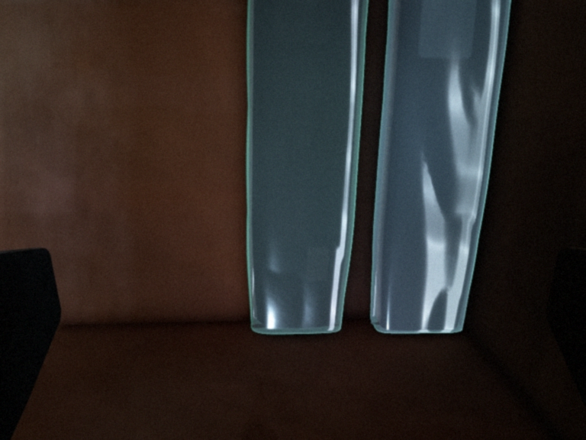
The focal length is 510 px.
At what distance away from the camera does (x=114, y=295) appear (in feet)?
0.971

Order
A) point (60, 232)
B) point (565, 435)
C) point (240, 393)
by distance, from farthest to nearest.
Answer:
1. point (60, 232)
2. point (240, 393)
3. point (565, 435)

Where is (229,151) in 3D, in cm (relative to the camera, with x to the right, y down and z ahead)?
(-3.5, -3.7, 27.8)

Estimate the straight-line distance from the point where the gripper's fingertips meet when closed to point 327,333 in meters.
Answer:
0.205

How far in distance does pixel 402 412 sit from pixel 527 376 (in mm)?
60

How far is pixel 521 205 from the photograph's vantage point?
23.6cm

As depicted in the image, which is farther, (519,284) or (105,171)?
(105,171)

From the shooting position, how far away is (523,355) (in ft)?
0.765

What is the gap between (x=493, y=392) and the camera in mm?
237

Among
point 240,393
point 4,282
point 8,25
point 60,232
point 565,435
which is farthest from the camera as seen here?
point 60,232

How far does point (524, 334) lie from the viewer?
9.16 inches

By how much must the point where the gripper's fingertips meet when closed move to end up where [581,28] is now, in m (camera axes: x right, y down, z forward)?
(0.108, -0.084, 0.102)

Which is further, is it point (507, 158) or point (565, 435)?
point (507, 158)

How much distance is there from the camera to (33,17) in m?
0.255

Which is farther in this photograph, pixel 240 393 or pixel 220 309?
pixel 220 309

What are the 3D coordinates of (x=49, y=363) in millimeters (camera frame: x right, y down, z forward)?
(-123, 72, 258)

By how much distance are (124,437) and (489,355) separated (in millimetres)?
182

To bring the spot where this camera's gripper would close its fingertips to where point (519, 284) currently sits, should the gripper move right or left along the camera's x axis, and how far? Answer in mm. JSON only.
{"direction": "right", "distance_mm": 103}

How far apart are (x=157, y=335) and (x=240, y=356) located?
0.175 feet

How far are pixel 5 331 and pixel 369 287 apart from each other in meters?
0.244

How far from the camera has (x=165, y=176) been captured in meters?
0.279

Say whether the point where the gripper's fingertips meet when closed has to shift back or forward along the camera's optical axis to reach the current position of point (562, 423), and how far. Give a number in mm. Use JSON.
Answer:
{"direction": "forward", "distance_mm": 111}

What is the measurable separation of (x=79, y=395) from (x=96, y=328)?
0.068m

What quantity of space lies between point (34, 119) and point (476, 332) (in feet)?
0.864

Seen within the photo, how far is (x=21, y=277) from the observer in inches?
3.17

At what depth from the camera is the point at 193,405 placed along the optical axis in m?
0.225

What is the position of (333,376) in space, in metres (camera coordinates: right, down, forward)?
(0.019, 0.076, 0.247)
